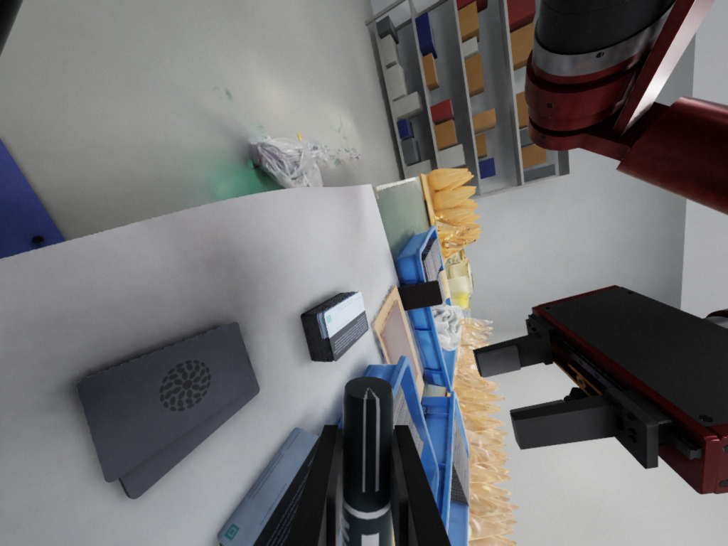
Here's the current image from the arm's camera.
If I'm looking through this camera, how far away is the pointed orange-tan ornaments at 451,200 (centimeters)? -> 94.0 cm
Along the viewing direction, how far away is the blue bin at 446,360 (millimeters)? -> 701 mm
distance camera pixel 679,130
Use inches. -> 7.8 in
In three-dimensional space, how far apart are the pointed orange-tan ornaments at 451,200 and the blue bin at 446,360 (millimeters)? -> 583 mm
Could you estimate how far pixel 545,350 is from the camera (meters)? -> 0.234 m
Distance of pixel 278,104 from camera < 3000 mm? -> yes
